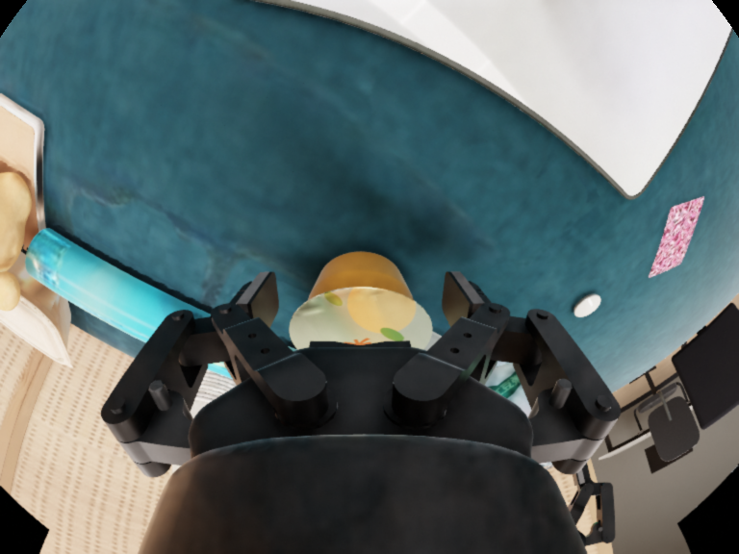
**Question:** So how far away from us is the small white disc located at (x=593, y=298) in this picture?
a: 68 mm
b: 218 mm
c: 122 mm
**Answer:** b

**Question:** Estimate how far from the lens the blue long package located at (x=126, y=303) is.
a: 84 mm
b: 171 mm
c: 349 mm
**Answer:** b

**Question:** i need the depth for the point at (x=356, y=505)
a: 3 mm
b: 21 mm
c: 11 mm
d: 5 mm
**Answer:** b

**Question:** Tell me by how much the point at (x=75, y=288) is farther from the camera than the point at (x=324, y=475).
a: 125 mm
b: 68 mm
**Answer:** a

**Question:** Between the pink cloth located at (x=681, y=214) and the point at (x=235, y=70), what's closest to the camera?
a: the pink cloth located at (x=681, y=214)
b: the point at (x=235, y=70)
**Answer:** b

